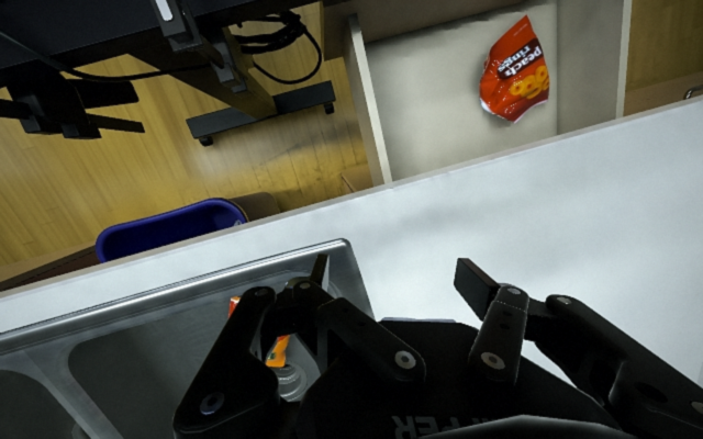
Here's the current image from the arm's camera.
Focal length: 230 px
(1) Which of the red snack bag @ [513, 54] and point [12, 166] is the camera farther from?
Solution: Point [12, 166].
(2) Point [665, 286] is how far from point [114, 211]?
Solution: 67.2 inches.
(3) Work out how far point [614, 233] is from the camera's viewpoint.
Solution: 12.7 inches.
(4) does point [114, 211] sit further than 87 inches away from the lens
(Y/N)
Solution: N.
(5) Can you estimate how far the red snack bag @ [513, 54] is from point [614, 233]?
Solution: 12.0 inches.
(6) depth from camera for point [531, 105]
Solution: 16.0 inches.
(7) what depth is point [47, 220] at
Solution: 40.6 inches.
